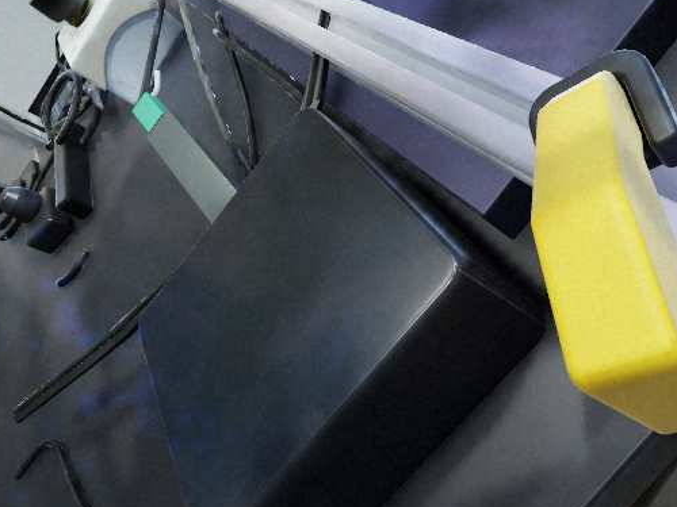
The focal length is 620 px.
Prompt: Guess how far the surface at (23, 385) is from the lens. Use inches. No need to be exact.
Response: 18in

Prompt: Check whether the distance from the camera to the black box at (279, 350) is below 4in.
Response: No

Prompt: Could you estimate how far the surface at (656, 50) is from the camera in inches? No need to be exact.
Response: 8in

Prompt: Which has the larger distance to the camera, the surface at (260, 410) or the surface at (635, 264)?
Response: The surface at (260, 410)

